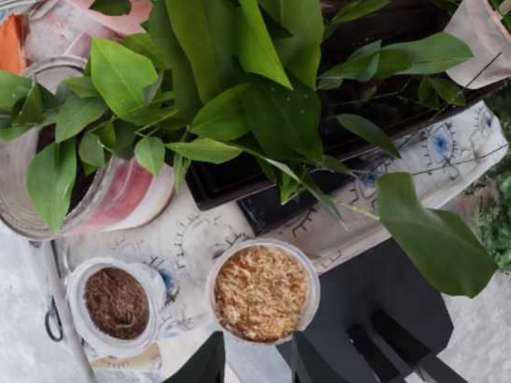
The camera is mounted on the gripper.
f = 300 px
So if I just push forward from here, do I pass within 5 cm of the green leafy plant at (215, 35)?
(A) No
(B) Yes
A
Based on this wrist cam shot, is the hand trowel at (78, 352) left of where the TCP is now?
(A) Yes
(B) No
A
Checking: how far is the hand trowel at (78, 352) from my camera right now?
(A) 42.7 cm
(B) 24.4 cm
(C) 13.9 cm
B
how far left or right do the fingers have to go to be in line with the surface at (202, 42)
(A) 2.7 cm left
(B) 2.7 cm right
A
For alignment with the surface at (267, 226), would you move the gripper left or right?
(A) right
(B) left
A
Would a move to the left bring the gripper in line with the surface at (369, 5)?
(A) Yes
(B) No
B
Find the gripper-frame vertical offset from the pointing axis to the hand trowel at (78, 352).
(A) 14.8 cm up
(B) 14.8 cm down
B
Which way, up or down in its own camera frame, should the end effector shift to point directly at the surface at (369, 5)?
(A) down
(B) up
B
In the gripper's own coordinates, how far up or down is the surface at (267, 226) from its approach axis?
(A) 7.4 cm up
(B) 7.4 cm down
B
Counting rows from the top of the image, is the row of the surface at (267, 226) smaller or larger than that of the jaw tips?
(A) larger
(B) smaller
B
